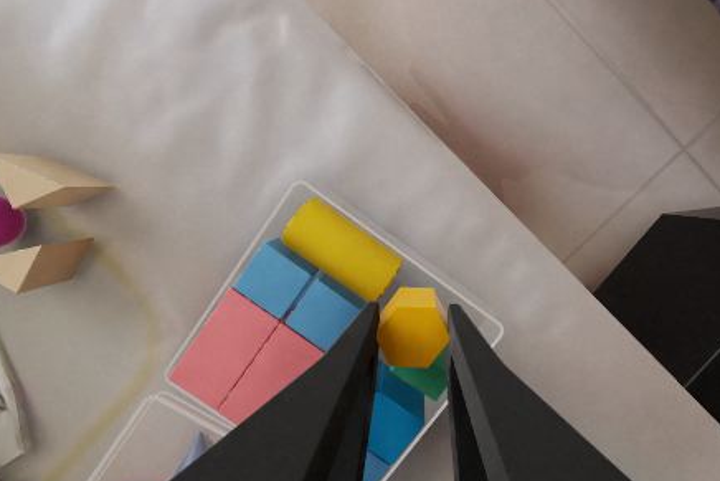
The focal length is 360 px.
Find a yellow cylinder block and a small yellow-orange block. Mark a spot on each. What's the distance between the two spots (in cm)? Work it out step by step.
Yellow cylinder block: at (336, 235), depth: about 11.6 cm
Small yellow-orange block: at (412, 334), depth: about 10.1 cm
Difference in the image plane: about 3.7 cm
Depth difference = 11.6 - 10.1 = 1.5 cm
Distance = sqrt(difference in the image plane^2 + depth difference^2) = sqrt(3.7^2 + 1.5^2) = 4.0 cm
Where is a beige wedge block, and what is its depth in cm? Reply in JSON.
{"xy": [45, 273], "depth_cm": 12.6}
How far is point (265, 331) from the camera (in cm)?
11.9
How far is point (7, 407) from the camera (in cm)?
14.6
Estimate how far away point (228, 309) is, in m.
0.12
